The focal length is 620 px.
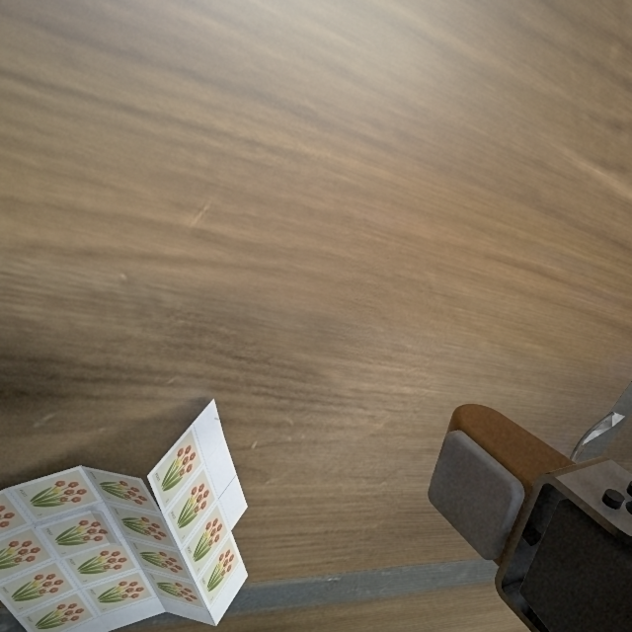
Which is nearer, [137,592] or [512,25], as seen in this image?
[512,25]

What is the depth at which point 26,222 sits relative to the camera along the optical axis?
170 mm

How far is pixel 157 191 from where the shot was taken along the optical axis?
0.181 m

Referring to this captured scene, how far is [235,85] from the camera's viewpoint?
6.91 inches

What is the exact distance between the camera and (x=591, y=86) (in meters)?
0.232

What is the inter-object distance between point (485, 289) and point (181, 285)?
0.133m

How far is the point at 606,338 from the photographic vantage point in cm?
32.4

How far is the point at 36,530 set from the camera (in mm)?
221

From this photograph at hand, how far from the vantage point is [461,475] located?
149 mm

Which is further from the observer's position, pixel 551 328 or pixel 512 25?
pixel 551 328

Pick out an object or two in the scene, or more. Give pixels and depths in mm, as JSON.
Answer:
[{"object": "white postage stamp sheet", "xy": [196, 554], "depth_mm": 238}]

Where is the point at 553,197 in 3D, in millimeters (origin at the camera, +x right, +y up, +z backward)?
(98, 48, -254)

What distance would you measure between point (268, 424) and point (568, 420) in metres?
0.192

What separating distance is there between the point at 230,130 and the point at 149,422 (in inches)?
4.24

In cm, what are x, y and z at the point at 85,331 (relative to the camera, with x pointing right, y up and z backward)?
(-7.3, -0.5, -19.4)

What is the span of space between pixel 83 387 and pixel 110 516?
56mm

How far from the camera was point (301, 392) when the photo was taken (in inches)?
9.79

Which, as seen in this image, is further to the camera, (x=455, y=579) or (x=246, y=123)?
(x=455, y=579)
